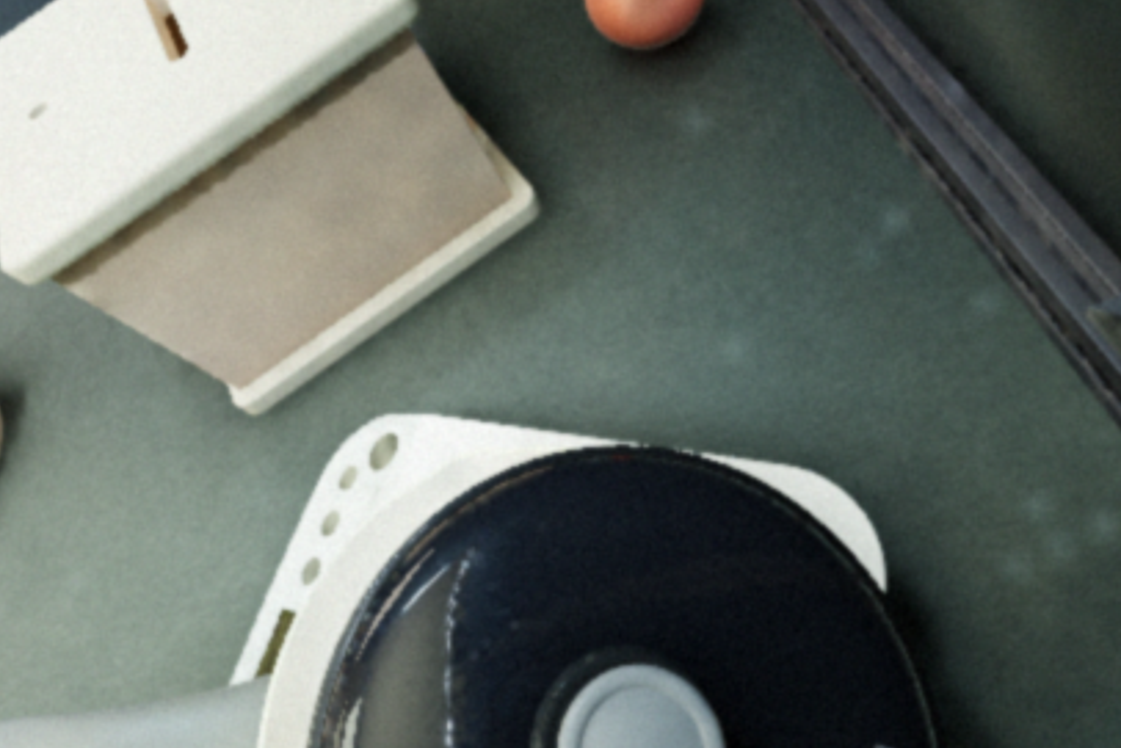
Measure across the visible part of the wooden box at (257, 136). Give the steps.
Real span ≈ 13.6 cm
Edges: (52, 280), (410, 30)
Apparent span = √((410 - 52)² + (280 - 30)²) = 437 px
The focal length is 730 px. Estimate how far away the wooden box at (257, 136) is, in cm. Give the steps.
Distance from the camera = focal length · real span / apparent span = 730 · 13.6 / 437 = 22.7 cm
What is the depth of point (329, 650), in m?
0.18
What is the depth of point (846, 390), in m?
0.23
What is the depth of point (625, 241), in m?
0.28
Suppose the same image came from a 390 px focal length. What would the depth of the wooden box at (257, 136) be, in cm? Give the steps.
Distance from the camera = focal length · real span / apparent span = 390 · 13.6 / 437 = 12.1 cm
